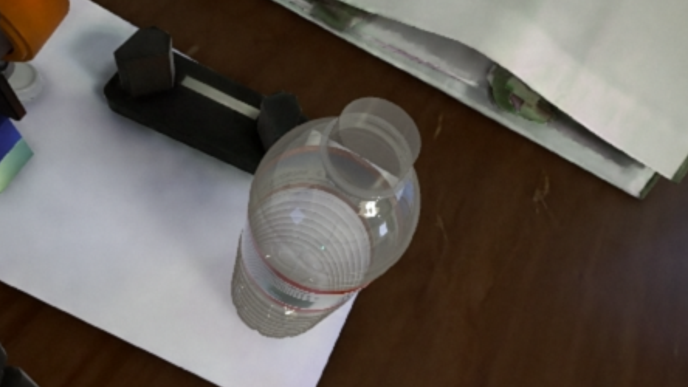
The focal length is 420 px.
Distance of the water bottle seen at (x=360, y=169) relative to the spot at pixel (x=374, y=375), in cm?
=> I get 21.6 centimeters.
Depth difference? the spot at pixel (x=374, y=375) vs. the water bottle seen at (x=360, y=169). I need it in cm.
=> The spot at pixel (x=374, y=375) is 16.9 centimeters farther back.
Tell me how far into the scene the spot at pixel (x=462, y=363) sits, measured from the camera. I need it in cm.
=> Around 30.4 centimeters.
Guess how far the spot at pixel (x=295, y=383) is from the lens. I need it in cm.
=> About 26.0 centimeters from the camera.
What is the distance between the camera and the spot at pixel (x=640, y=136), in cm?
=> Maybe 38.1 centimeters.
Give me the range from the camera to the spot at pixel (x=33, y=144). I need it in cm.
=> 28.3 centimeters or so.
